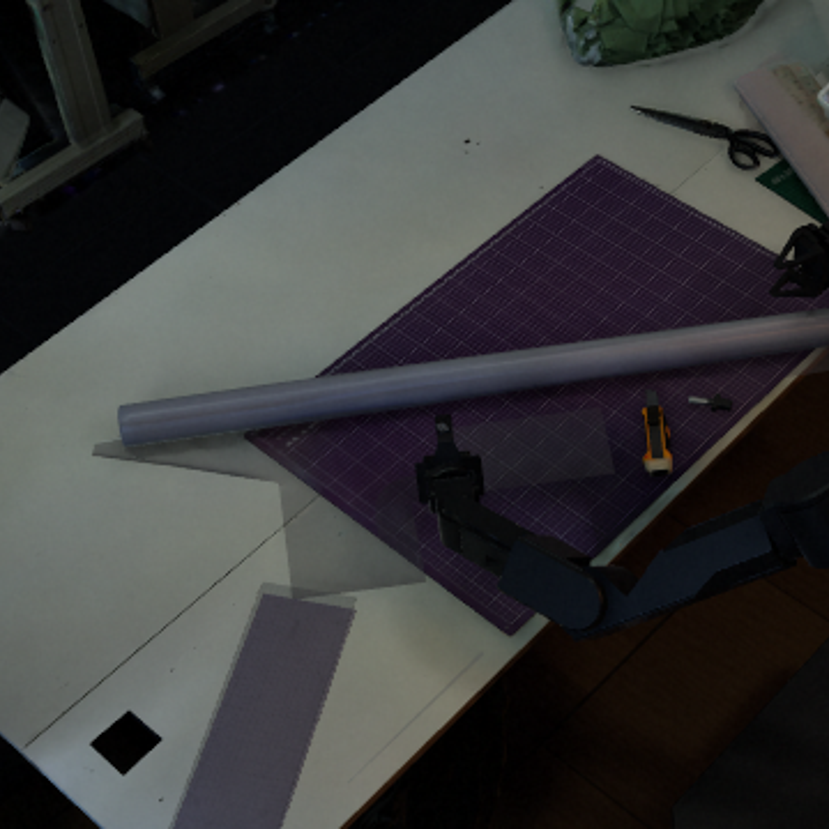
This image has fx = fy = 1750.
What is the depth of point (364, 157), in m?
3.333
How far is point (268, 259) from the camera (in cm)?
317.0
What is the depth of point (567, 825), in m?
3.322
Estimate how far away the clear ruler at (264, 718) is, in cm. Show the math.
Actual span ≈ 15.0 cm
Edge pixels: (221, 702), (313, 737)
Span in the image = √((313 - 221)² + (737 - 702)²) = 98 px
Distance from the camera = focal length × actual span / span in the image = 1750 × 15.0 / 98 = 267.9 cm
